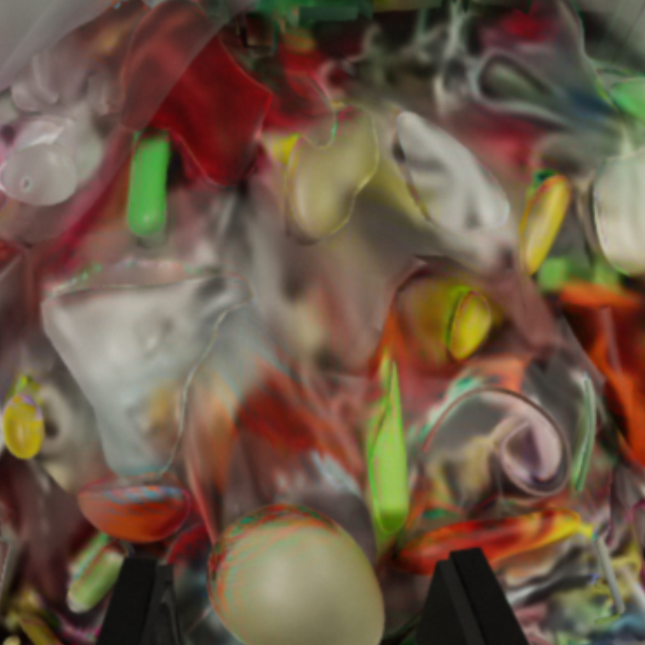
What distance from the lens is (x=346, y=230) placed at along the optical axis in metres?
0.184

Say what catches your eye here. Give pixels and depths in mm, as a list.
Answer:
- white packet (160,350): 190 mm
- cream egg-shaped trinket (325,579): 124 mm

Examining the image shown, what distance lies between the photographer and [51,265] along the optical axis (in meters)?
0.196

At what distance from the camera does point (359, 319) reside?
0.526 feet

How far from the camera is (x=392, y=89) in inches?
8.37

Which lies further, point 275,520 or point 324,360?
point 324,360

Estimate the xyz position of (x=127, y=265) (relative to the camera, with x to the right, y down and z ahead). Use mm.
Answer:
(-80, -23, 214)

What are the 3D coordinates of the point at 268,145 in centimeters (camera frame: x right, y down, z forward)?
(-2.1, -7.2, 21.1)

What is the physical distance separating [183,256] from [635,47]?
0.661ft

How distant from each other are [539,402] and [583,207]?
0.210 feet

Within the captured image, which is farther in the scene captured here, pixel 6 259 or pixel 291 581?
pixel 6 259

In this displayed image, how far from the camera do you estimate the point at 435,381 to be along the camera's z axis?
0.166m

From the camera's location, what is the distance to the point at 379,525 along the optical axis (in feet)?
0.474

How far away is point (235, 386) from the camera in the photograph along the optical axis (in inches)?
7.03

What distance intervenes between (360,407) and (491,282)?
0.053 meters

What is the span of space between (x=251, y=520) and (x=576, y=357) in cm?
11.4

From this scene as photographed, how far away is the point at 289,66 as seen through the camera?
0.822 ft

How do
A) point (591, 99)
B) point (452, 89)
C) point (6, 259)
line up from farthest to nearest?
point (6, 259), point (452, 89), point (591, 99)
